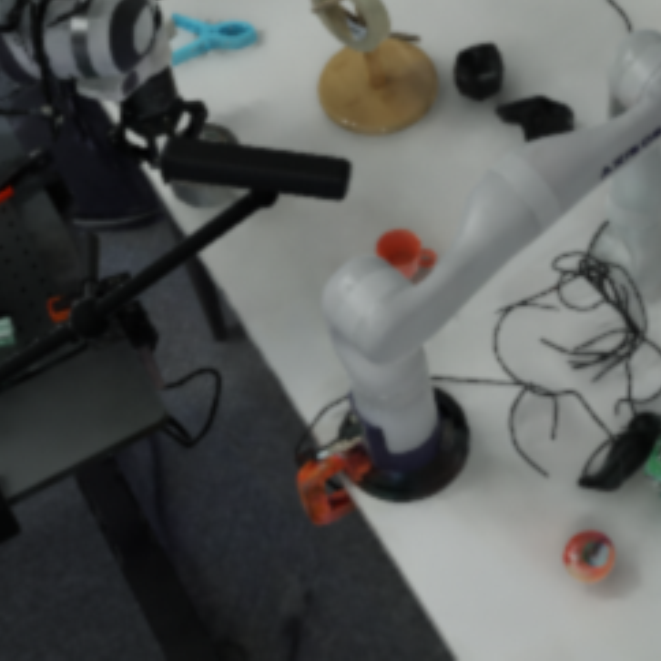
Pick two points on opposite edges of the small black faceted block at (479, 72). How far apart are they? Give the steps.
Actual span ≈ 7.7 cm
Opposite edges: (479, 43), (479, 101)
Span in the image = 101 - 43 = 58 px
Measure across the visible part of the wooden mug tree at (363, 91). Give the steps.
Actual span ≈ 16.5 cm
Opposite edges: (320, 104), (436, 70)
Span in the image = √((436 - 320)² + (104 - 70)²) = 121 px
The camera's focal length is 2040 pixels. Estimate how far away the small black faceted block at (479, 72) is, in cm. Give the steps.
Distance from the camera = focal length × actual span / span in the image = 2040 × 7.7 / 58 = 270.8 cm
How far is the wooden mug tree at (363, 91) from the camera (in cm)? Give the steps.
Distance from the camera = focal length × actual span / span in the image = 2040 × 16.5 / 121 = 278.2 cm
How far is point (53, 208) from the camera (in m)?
2.588
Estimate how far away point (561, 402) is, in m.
2.498
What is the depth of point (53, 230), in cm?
256.8
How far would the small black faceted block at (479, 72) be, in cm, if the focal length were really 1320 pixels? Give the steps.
Distance from the camera = focal length × actual span / span in the image = 1320 × 7.7 / 58 = 175.2 cm
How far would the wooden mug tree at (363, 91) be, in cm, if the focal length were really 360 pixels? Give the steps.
Distance from the camera = focal length × actual span / span in the image = 360 × 16.5 / 121 = 49.1 cm
